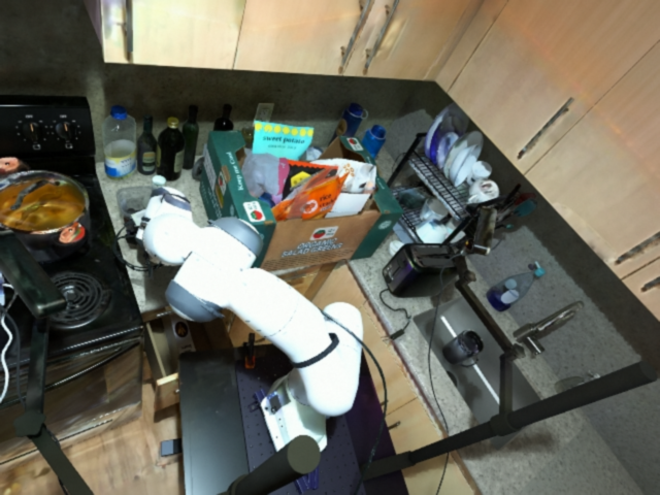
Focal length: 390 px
- Find the depth of the dish rack at <417, 142>. Give it in centimetres.
- 157 cm.
- Could you estimate how far point <142, 461> is from the camera (centimetres)?
- 166 cm.
- If I'm looking through this camera, how far away is point <269, 349> (centimetres)?
- 124 cm.
- Okay, point <581, 138> versus point <503, 296>: which one's closer to the camera?
- Point <581, 138>.
